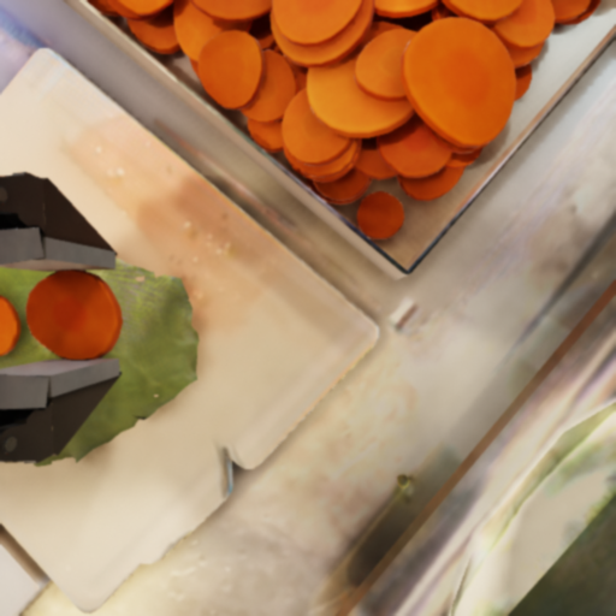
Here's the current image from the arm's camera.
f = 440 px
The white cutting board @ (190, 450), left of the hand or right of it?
right
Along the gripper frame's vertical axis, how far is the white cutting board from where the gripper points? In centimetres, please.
down: 6.5 cm
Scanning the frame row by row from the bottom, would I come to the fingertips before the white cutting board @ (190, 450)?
no
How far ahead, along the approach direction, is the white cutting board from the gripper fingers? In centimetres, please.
around 5.1 cm
